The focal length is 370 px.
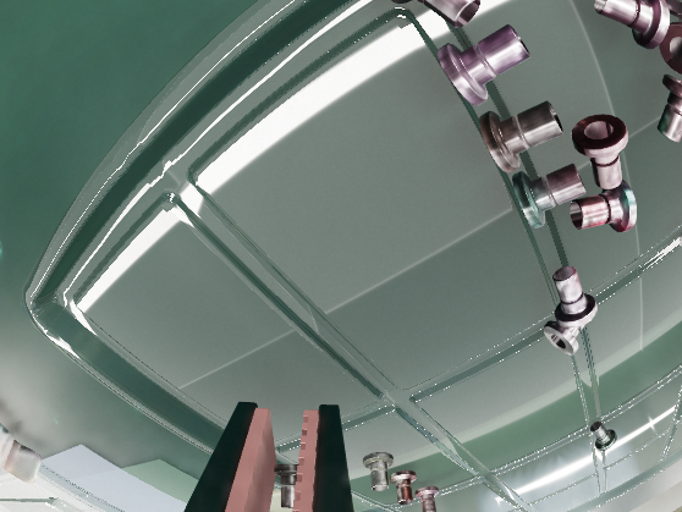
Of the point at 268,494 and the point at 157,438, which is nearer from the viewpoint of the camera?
the point at 268,494

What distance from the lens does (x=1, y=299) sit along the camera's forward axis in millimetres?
70

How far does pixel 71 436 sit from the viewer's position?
10.9cm

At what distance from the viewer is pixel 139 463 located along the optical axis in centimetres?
11.5

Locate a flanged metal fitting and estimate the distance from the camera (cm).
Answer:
(625, 11), 3.3 cm

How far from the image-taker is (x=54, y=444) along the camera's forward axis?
0.12m

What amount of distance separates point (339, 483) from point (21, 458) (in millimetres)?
172

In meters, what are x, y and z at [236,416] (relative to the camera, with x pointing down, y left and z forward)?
(0.033, 0.021, 0.067)

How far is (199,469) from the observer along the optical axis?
4.46 inches

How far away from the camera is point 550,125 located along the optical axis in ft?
0.13

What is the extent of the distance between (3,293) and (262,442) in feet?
0.27

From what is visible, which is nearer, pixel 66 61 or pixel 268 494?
pixel 66 61

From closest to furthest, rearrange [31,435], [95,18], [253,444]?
1. [95,18]
2. [253,444]
3. [31,435]

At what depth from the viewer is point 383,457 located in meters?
0.10

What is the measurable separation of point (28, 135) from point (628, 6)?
10.2cm

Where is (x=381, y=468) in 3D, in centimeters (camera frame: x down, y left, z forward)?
(6.2, -1.2, 9.3)

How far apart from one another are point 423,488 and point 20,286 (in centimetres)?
14.4

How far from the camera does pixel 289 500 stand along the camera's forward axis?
6.8cm
